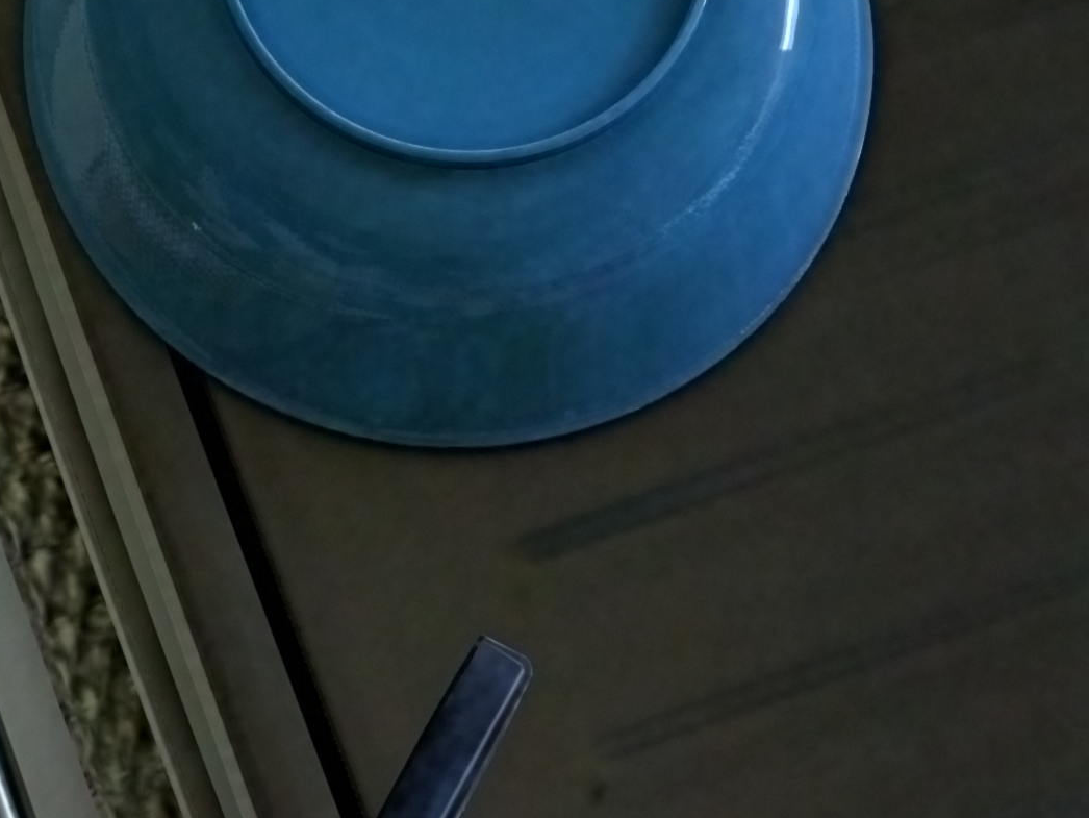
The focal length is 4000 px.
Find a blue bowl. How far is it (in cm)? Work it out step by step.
Pixel: (436, 15)
Edges: (31, 116), (868, 116)
Span in the image = 868 - 31 = 837 px
Real span ≈ 11.3 cm
Depth = focal length * real span / span in the image = 4000 * 11.3 / 837 = 54.0 cm
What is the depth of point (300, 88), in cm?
50.5
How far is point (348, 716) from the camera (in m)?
0.526
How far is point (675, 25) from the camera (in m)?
0.512
